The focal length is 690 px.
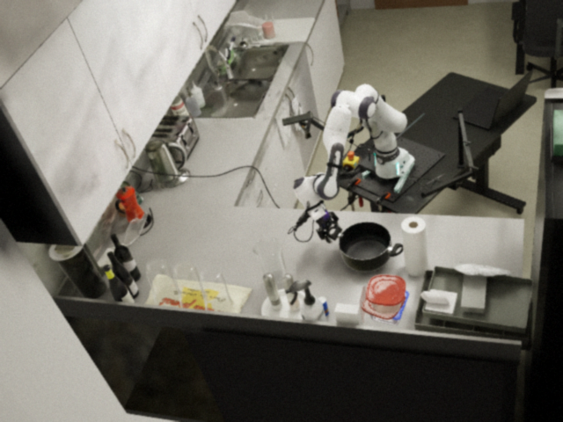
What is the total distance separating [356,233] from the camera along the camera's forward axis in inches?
131.52

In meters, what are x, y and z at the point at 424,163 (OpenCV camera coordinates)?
(0.774, -0.259, 3.732)

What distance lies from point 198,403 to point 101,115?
1.791m

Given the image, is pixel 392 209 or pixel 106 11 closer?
pixel 106 11

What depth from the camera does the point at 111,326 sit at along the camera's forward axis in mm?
3850

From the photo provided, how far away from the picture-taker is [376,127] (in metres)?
3.437

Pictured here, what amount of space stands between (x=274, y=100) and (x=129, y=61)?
132.4 centimetres

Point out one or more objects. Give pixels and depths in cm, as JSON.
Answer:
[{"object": "cupboard door", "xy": [120, 38], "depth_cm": 317.6}, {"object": "black cooking pot", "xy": [365, 254], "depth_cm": 328.7}, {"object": "crumpled white cloth", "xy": [479, 273], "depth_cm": 285.5}]

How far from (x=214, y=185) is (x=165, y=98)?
0.574 m

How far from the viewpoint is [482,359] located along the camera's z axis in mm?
2784

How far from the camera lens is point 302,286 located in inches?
111.84

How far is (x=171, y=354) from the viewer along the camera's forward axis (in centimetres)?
423.7

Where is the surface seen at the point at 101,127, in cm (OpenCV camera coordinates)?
(-80.0, -37.0, 306.8)

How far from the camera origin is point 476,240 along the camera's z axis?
3.221m

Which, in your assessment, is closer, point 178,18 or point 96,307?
point 96,307

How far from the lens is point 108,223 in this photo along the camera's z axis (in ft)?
12.285

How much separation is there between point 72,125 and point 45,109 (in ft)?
0.601

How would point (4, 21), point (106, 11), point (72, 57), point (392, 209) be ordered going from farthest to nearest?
point (392, 209), point (106, 11), point (72, 57), point (4, 21)
